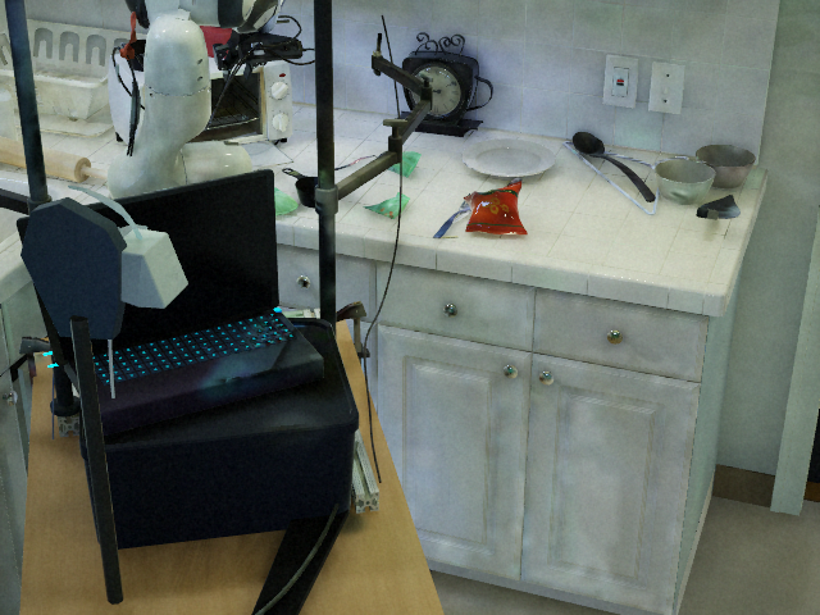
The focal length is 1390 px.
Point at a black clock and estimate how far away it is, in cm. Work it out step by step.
Pixel: (459, 74)
Edge pixels: (443, 135), (450, 39)
Apparent size = sqrt((450 - 443)**2 + (135 - 39)**2) = 96 px
Actual size ~ 22.9 cm
Distance from the camera = focal length * actual size / apparent size = 1390 * 22.9 / 96 = 331.6 cm
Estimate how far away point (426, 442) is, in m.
3.043
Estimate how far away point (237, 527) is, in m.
2.174
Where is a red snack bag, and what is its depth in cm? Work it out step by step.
Pixel: (497, 221)
Edge pixels: (491, 189), (496, 234)
Apparent size = sqrt((496 - 491)**2 + (234 - 189)**2) = 45 px
Actual size ~ 9.3 cm
Distance from the camera = focal length * actual size / apparent size = 1390 * 9.3 / 45 = 287.3 cm
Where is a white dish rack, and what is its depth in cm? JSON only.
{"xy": [55, 89], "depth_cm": 329.7}
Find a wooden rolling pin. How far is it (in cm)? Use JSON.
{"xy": [59, 168], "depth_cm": 304.5}
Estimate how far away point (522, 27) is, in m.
3.183
